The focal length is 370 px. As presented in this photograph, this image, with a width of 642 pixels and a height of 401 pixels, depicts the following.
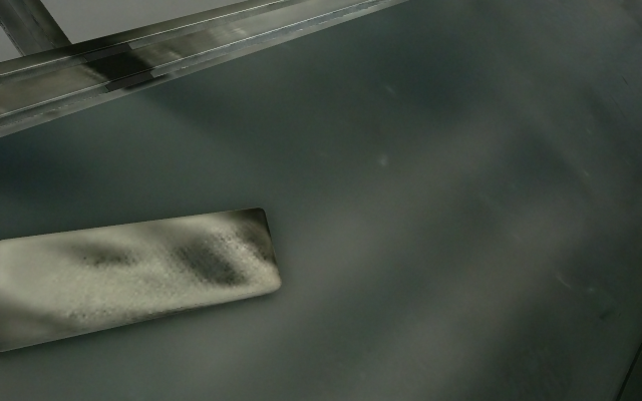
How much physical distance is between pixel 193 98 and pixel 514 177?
278 millimetres

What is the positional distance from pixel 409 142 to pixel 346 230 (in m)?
0.10

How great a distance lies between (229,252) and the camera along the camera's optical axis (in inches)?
8.41

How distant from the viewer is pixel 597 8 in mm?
545

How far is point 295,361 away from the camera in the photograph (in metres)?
0.21

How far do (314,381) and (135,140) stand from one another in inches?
7.36

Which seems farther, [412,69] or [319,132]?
[412,69]

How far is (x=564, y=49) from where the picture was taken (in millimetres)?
462

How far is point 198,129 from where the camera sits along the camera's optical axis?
260 mm

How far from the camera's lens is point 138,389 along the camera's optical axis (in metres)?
0.18

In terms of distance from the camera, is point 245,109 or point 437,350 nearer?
point 437,350

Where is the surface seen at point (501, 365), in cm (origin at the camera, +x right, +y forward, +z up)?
(12.0, 24.6, -11.0)

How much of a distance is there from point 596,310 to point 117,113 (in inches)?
15.07

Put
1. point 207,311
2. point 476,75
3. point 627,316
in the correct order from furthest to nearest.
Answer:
point 476,75 > point 627,316 > point 207,311

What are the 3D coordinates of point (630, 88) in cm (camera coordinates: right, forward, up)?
(38.9, 46.6, 14.1)

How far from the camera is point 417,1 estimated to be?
0.41m

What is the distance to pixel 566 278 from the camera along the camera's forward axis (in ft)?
0.97
